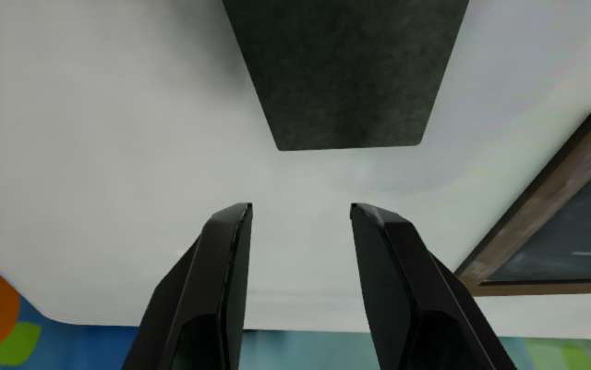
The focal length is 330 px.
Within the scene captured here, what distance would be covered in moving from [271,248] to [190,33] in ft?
0.492

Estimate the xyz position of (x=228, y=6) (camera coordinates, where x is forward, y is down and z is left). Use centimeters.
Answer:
(8.0, -4.3, 1.6)

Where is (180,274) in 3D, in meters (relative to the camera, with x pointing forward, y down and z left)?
(0.071, 0.019, 0.024)

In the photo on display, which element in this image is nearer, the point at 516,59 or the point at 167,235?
the point at 516,59

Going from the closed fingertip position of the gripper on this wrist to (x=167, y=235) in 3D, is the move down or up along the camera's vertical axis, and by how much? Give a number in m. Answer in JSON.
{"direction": "down", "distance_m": 0.023}

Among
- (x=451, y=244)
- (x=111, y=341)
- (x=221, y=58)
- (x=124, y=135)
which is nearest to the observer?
(x=221, y=58)

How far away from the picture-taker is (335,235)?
8.60 inches

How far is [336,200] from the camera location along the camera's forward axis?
0.621 feet

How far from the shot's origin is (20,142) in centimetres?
14.9

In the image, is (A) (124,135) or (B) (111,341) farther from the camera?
(B) (111,341)

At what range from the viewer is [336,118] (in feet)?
0.353

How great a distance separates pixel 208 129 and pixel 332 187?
0.237 ft

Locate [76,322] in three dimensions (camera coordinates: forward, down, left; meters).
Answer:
(0.327, 0.134, 0.215)

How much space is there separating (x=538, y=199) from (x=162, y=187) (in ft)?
0.668

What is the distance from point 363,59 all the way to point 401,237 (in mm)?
50

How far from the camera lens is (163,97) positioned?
13.4 cm

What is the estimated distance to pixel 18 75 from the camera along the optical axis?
0.124 metres

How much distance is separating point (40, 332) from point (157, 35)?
33.2 centimetres

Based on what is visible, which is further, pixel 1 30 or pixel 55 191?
pixel 55 191

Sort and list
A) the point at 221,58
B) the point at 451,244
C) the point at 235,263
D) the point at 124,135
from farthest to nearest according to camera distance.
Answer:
1. the point at 451,244
2. the point at 124,135
3. the point at 221,58
4. the point at 235,263

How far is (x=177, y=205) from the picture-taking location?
0.188 metres

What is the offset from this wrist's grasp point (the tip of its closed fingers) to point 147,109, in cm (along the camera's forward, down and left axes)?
(2.9, -4.0, 6.4)

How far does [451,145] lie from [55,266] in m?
0.270

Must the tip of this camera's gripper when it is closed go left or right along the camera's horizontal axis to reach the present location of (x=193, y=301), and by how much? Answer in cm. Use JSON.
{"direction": "left", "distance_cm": 2.0}

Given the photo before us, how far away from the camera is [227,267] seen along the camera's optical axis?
0.210 feet

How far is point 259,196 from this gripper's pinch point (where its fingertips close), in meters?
0.079

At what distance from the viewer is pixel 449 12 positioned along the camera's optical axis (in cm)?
8.3
